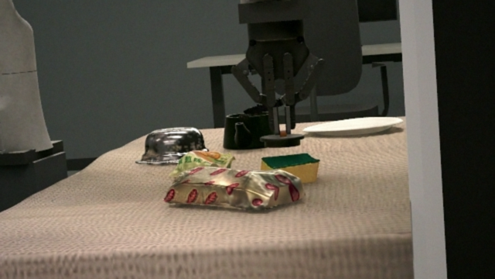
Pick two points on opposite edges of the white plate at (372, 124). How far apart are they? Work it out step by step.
Actual size ≈ 17.5 cm
Edge pixels: (303, 131), (402, 121)
Apparent size = √((402 − 303)² + (131 − 121)²) = 100 px
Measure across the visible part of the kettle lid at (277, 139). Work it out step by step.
Actual size ≈ 5.7 cm
Edge pixels: (259, 139), (302, 139)
Apparent size = 302 − 259 = 43 px
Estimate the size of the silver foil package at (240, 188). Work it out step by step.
Actual size ≈ 16.1 cm
Edge pixels: (170, 186), (303, 190)
Apparent size = √((303 − 170)² + (190 − 186)²) = 133 px
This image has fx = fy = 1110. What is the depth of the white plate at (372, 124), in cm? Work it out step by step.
Distance = focal length × actual size / apparent size = 1110 × 17.5 / 100 = 194.2 cm
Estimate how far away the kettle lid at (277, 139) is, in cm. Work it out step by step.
Distance = focal length × actual size / apparent size = 1110 × 5.7 / 43 = 147.1 cm
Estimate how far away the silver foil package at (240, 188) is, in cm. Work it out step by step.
Distance = focal length × actual size / apparent size = 1110 × 16.1 / 133 = 134.4 cm
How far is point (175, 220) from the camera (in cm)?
123.2
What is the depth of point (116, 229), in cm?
120.7
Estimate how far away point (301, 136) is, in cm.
146.7
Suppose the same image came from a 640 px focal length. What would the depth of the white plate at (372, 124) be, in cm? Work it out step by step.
Distance = focal length × actual size / apparent size = 640 × 17.5 / 100 = 112.0 cm
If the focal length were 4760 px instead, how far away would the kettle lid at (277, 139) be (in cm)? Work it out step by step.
Distance = focal length × actual size / apparent size = 4760 × 5.7 / 43 = 631.0 cm
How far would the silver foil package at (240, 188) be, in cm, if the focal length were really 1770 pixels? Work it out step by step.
Distance = focal length × actual size / apparent size = 1770 × 16.1 / 133 = 214.3 cm
